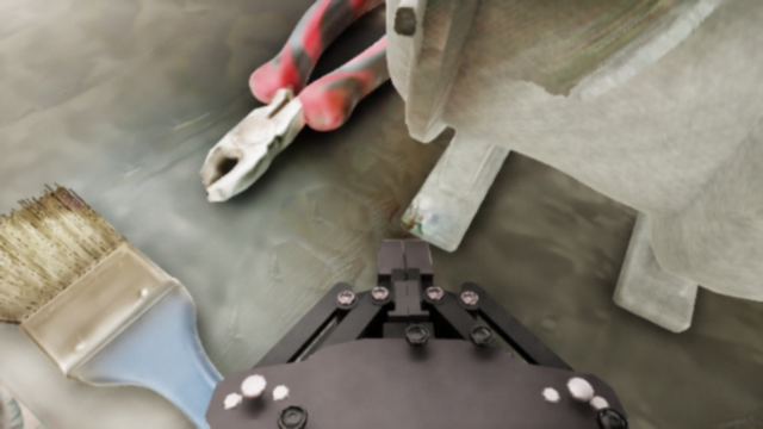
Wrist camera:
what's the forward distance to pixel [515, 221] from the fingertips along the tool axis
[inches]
About 1.1 in along the axis.
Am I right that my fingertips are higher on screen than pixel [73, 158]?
Nope.
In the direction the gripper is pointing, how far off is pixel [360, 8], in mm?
About 156 mm.
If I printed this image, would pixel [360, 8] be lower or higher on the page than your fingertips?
In the image, pixel [360, 8] appears higher than the fingertips.
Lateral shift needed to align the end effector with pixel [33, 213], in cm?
It's 14.7 cm left.
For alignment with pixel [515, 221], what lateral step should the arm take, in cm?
About 5.2 cm right, I think.
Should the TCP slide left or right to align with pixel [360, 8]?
From what I can see, left.
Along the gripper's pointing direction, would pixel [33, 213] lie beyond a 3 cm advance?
Nope.
